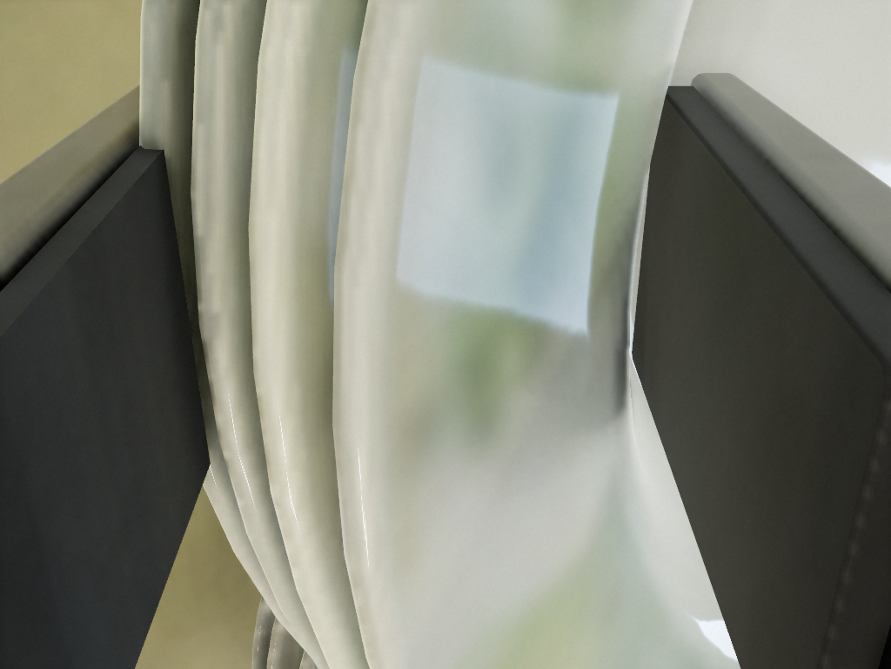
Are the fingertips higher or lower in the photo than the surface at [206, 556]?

higher

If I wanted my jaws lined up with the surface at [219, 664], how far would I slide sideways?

8.4cm left

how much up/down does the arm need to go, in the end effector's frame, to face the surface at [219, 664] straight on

24.3cm down

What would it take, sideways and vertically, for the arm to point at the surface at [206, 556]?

8.3cm left and 19.1cm down

